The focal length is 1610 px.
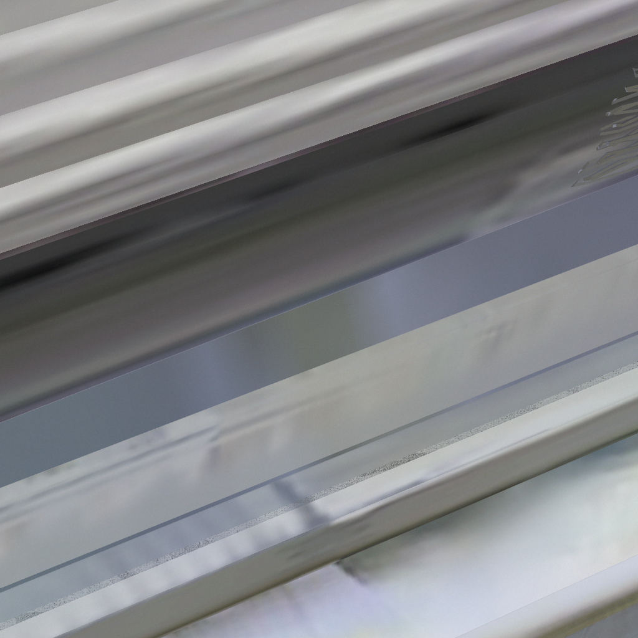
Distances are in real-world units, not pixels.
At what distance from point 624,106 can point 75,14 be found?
0.510 feet

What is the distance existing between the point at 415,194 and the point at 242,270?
0.046 m

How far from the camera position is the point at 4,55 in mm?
298

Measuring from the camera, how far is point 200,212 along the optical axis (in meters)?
0.357

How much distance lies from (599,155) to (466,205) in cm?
4.0

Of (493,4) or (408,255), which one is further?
(408,255)

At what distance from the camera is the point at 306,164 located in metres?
0.367

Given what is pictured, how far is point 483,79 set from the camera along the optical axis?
375 mm

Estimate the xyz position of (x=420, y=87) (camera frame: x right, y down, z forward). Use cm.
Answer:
(2.3, -5.3, 36.7)

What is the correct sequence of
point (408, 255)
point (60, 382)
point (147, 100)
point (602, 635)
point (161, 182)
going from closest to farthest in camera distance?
point (147, 100) → point (161, 182) → point (60, 382) → point (408, 255) → point (602, 635)

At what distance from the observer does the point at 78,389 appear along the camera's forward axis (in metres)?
0.385

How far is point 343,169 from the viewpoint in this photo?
0.368 metres

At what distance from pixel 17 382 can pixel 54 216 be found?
0.049 meters

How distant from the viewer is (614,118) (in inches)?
15.98

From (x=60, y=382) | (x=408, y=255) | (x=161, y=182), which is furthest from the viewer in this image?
(x=408, y=255)

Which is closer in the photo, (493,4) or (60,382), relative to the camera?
(493,4)

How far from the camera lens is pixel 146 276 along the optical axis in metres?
0.362

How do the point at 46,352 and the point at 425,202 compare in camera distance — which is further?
the point at 425,202

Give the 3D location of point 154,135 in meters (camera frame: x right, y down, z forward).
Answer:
(-0.034, -0.038, 0.334)

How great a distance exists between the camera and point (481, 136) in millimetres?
383

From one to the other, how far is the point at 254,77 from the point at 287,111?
0.060ft

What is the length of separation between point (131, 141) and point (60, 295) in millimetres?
41

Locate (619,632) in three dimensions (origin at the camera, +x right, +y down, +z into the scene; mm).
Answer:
(145, 151, 779)
